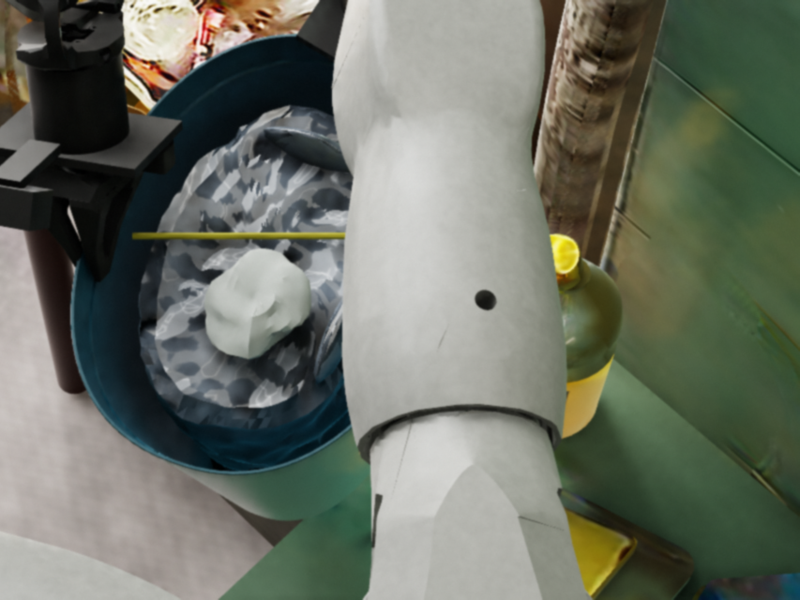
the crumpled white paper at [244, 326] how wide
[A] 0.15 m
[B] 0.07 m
B
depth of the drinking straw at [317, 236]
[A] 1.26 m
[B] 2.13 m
A
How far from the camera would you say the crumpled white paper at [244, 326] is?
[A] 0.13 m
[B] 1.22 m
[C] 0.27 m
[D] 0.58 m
B
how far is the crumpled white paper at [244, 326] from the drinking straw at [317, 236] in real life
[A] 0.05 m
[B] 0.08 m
B
